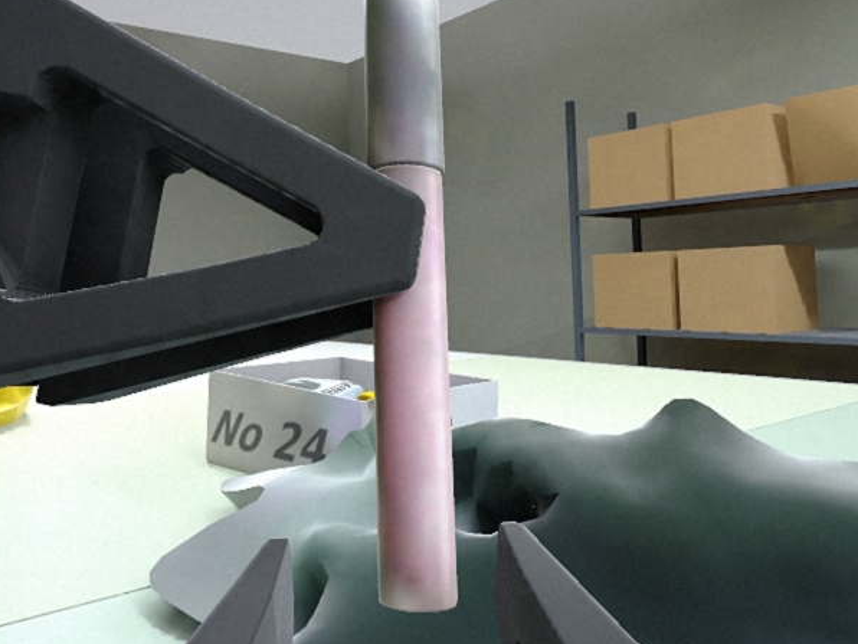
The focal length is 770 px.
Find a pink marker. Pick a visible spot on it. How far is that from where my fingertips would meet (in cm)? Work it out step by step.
Where the fingertips would meet: at (393, 566), depth ≈ 11.0 cm
Pink marker: at (399, 464), depth ≈ 11.7 cm
Forward = object depth − fingertip depth = 11.7 − 11.0 = 0.7 cm
Right of the fingertips ≈ 0.1 cm
Down from the fingertips ≈ -1.3 cm
Straight-line distance = √(forward² + right² + down²) = √(0.7² + 0.1² + (-1.3)²) = 1.5 cm
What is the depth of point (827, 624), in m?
0.434
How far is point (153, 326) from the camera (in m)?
0.116
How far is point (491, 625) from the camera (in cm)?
42.2
